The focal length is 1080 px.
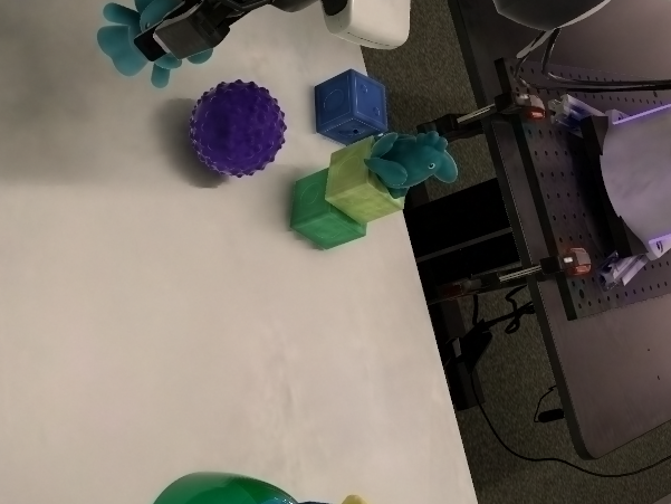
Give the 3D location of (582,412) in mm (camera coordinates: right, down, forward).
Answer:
(264, 172, 1160)

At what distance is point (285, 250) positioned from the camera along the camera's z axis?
1.030 metres

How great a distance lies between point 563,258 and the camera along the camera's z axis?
44.14 inches

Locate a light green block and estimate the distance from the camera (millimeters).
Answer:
[363,207], 1013 millimeters

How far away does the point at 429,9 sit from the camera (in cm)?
264.0

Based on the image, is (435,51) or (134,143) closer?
(134,143)

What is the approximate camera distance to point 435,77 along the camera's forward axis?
2.576 m

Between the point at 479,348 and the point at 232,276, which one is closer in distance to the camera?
the point at 232,276

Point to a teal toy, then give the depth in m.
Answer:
(428,153), 0.957 m

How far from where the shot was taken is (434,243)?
4.377ft

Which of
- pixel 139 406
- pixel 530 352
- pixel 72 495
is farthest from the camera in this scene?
pixel 530 352

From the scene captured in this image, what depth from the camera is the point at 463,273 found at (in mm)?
2099

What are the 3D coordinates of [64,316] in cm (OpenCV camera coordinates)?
(-20.5, 4.9, 82.1)

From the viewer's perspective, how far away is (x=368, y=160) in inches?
38.37

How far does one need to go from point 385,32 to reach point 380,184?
317mm

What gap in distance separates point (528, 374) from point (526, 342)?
79 millimetres

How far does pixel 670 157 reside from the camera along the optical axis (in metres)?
1.209

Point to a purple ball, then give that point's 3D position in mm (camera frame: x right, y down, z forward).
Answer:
(249, 127), at (-73, -106, 922)

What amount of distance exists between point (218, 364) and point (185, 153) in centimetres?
19.1

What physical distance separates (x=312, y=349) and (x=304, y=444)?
3.62 inches
